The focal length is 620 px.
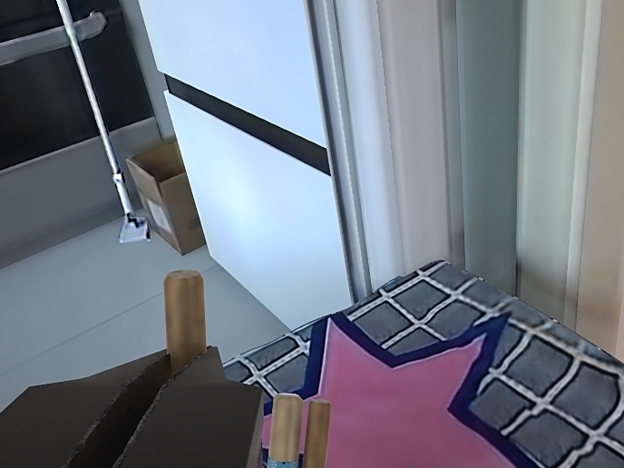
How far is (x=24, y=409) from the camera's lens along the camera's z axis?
72 mm

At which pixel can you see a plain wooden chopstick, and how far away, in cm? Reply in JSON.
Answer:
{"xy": [180, 320], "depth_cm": 9.9}

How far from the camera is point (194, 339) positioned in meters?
0.101

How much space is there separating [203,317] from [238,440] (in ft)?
0.127

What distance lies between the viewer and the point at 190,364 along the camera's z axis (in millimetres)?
94

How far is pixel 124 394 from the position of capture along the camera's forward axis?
0.255 ft

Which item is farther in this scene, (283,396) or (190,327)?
(283,396)

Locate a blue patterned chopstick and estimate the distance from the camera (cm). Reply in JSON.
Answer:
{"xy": [286, 460], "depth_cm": 17.1}

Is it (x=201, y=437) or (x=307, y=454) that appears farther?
(x=307, y=454)

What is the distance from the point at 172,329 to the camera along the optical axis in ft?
0.328

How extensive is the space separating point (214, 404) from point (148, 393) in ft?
0.063

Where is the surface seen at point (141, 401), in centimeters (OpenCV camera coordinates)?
(-2.3, 2.3, 8.5)

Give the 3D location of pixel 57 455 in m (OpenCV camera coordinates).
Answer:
(-0.025, 0.022, 0.062)

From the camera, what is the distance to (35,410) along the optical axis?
0.237ft

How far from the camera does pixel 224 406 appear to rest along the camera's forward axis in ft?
0.239

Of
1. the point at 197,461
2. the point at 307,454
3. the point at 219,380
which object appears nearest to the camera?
the point at 197,461

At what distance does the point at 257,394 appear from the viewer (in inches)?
3.00
